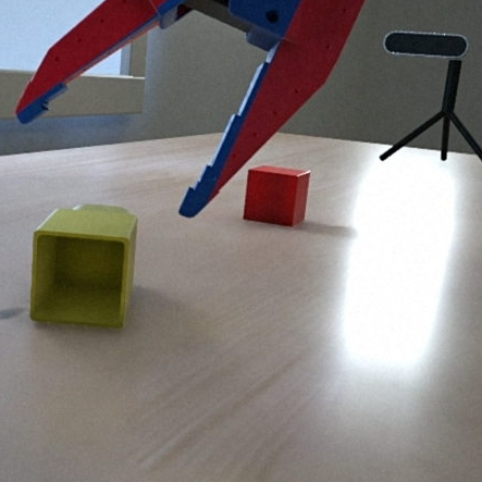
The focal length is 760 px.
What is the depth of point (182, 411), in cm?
19.5
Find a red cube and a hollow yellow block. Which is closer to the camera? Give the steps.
Red cube: pixel (282, 198), depth ≈ 44.6 cm
Hollow yellow block: pixel (63, 288), depth ≈ 28.5 cm
Depths: 28.5 < 44.6
Answer: hollow yellow block
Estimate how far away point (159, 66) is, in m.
1.303
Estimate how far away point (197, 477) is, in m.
0.165
